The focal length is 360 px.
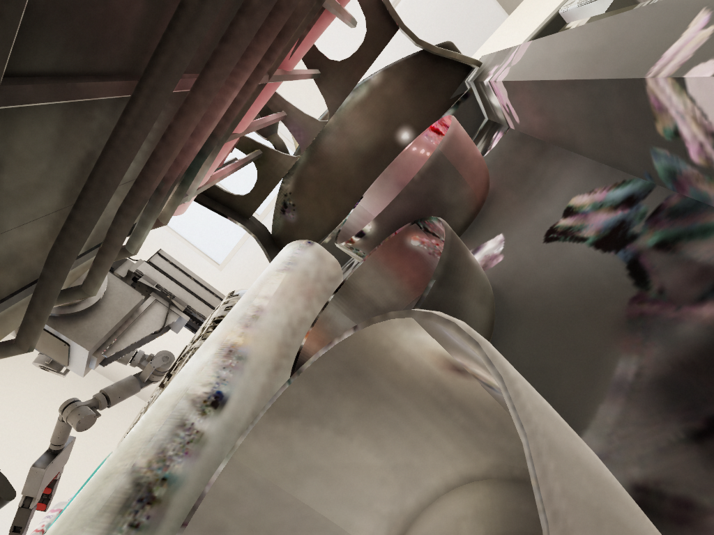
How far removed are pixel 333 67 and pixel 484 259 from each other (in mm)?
231

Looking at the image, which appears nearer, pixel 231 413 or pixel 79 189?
pixel 79 189

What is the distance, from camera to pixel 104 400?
1263mm

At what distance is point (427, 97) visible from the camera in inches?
12.47

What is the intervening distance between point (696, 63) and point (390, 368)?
0.088 metres

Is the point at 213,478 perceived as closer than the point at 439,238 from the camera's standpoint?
Yes

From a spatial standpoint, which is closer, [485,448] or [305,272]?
[485,448]

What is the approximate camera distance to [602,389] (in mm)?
83

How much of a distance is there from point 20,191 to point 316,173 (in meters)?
0.286

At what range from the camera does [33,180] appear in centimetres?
8.9

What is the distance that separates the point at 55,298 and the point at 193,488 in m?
0.079

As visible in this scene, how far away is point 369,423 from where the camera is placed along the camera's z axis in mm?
95

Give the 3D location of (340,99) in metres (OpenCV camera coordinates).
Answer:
(-0.014, -0.146, 0.317)

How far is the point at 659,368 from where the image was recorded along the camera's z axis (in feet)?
0.251

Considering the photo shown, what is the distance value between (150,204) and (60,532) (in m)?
0.118

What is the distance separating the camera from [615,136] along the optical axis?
0.111 metres

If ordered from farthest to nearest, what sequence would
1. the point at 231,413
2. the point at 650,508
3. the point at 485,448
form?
the point at 231,413, the point at 485,448, the point at 650,508

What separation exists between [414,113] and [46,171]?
0.289 m

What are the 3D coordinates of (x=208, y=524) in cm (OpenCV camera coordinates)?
(-3.5, 6.0, 8.6)

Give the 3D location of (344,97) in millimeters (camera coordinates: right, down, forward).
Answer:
(-11, -148, 316)

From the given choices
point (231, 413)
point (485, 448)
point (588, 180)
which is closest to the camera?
point (485, 448)

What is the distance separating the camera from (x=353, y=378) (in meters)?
0.090

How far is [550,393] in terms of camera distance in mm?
92
